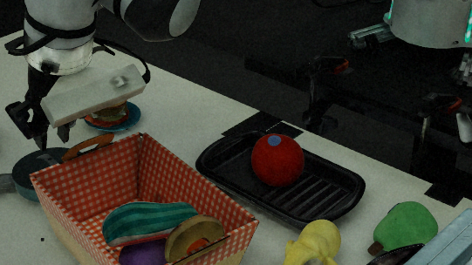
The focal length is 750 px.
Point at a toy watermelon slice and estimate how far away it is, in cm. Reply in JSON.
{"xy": [135, 215], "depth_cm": 89.2}
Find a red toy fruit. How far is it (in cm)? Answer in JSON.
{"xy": [283, 165], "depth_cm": 110.1}
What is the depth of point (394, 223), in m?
1.001
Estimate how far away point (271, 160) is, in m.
1.103
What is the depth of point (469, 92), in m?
1.252
